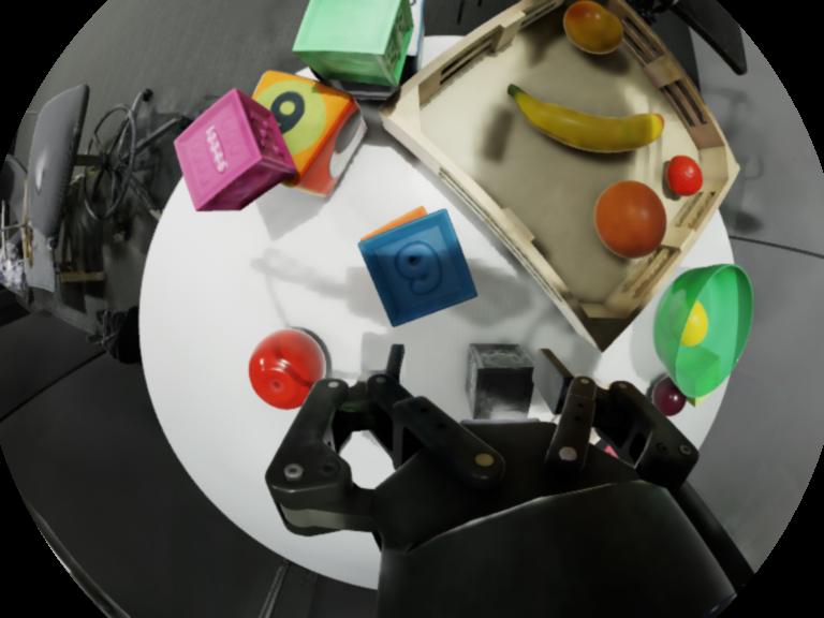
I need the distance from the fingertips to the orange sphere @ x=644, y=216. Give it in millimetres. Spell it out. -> One hundred eighty-one millimetres.
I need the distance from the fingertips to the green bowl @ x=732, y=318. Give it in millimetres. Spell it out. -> Three hundred sixty-one millimetres.
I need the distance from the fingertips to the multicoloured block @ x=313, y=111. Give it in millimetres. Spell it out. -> One hundred eighty-nine millimetres.
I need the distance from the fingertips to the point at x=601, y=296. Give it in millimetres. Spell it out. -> One hundred ninety-four millimetres.
